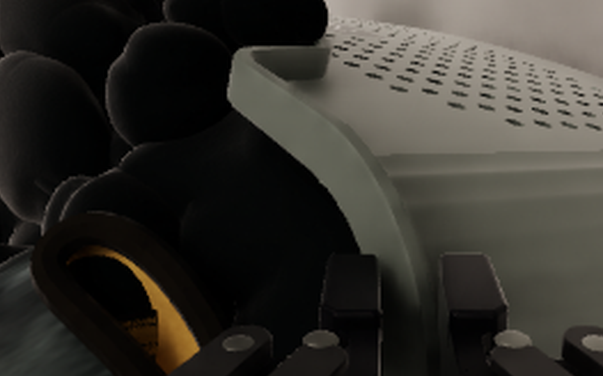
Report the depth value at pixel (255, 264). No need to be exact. Roughly 16 cm
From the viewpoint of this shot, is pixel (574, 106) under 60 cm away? Yes
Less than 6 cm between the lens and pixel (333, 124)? No
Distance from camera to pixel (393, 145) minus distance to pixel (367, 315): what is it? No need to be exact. Roughly 5 cm
